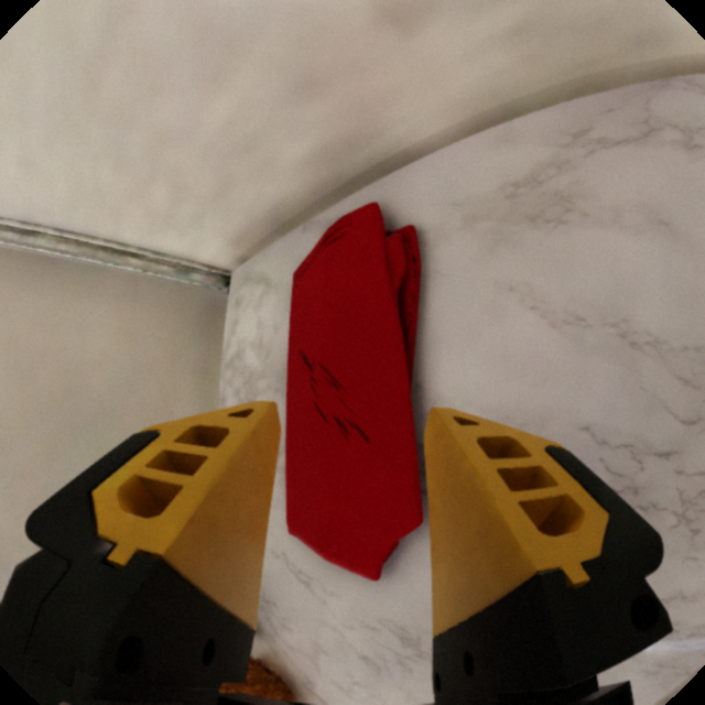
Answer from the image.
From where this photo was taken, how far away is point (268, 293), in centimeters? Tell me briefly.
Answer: The depth of point (268, 293) is 33.1 cm.
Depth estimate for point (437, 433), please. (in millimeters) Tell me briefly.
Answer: Point (437, 433) lies at roughly 80 mm from the camera.
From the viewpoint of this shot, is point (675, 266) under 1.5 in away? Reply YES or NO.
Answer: NO
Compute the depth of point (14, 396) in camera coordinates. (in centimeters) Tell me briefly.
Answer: Point (14, 396) lies at roughly 24.8 cm from the camera.
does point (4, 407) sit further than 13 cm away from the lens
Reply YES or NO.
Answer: YES
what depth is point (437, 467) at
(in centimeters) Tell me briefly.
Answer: The estimated depth of point (437, 467) from the camera is 7.7 cm.
